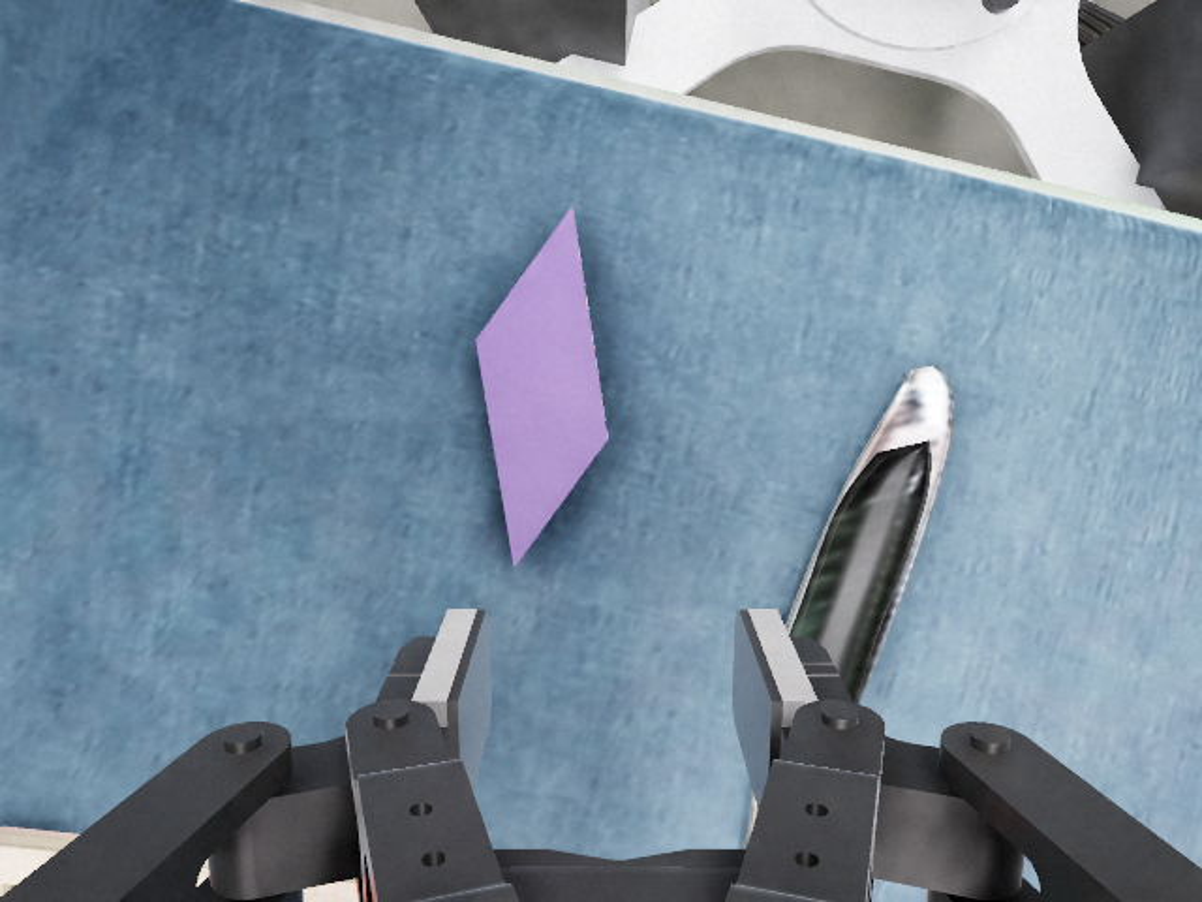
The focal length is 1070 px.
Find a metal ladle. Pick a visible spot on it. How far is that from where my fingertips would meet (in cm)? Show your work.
Where the fingertips would meet: pixel (611, 671), depth: about 18.5 cm
Metal ladle: pixel (864, 536), depth: about 22.9 cm
Ahead = object depth - fingertip depth = 22.9 - 18.5 = 4.4 cm
Right of the fingertips: about 5.5 cm
Down from the fingertips: about -2.0 cm
Total distance = sqrt(ahead^2 + right^2 + down^2) = sqrt(4.4^2 + 5.5^2 + (-2.0)^2) = 7.3 cm
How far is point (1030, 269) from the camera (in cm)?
23.1
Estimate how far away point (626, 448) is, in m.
0.236
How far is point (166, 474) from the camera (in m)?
0.239
